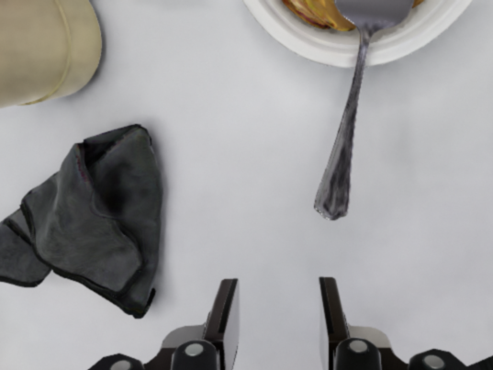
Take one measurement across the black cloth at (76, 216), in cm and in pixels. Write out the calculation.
Real size ≈ 12.4 cm
Edges: (14, 211), (161, 223)
Apparent size = √((161 - 14)² + (223 - 211)²) = 147 px
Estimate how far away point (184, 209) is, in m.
0.364
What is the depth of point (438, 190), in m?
0.339
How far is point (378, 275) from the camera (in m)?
0.377
